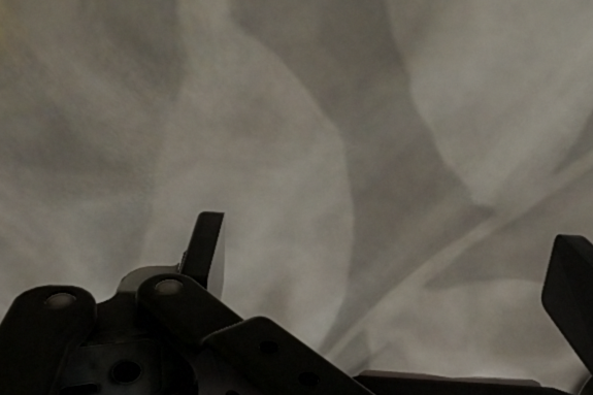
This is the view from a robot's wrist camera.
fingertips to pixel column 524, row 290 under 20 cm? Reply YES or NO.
YES.

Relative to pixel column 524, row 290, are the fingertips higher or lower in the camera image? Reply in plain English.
In the camera image, the fingertips appear higher than pixel column 524, row 290.

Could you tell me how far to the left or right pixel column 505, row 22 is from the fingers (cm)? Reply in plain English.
3.7 cm right.

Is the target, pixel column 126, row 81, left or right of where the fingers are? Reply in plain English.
Pretty sure it's left.

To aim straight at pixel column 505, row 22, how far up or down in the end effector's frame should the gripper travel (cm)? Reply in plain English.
Offset is 5.6 cm up.

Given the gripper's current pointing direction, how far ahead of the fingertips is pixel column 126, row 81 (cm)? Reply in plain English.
That'd be 2.3 cm.

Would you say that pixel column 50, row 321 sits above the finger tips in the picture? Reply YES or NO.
NO.

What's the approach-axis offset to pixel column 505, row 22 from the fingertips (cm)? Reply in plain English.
Close to 2.8 cm.

